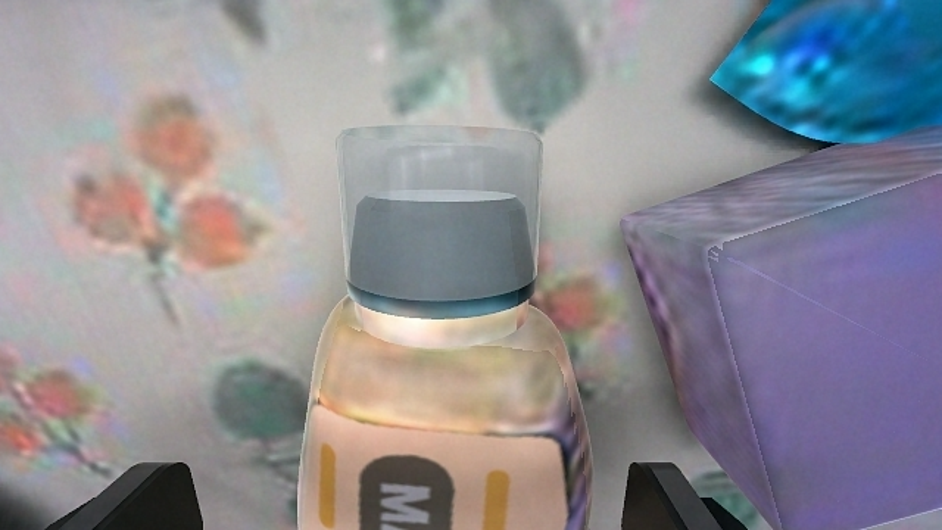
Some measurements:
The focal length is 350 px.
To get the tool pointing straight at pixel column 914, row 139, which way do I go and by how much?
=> right 11.1cm and up 6.9cm
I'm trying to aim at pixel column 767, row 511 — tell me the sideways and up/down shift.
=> right 8.4cm and down 1.7cm
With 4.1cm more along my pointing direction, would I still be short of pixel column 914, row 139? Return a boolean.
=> false
